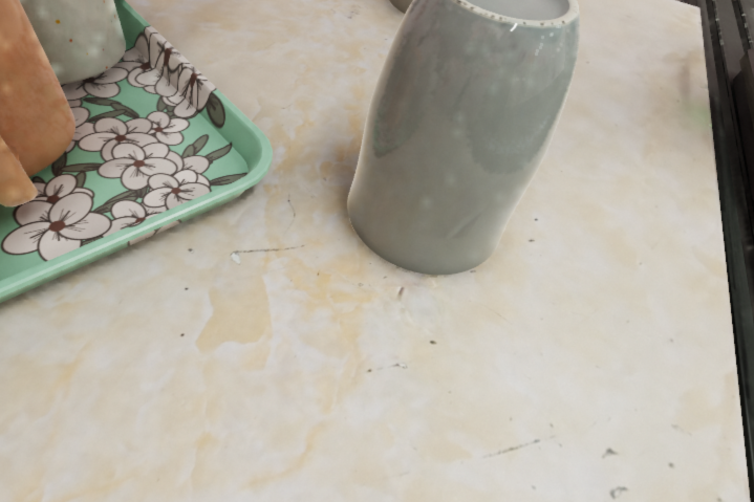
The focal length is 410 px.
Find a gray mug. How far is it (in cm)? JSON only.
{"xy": [493, 114], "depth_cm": 13.7}
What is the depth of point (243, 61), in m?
0.283
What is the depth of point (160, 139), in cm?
22.8
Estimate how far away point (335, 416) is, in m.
0.159
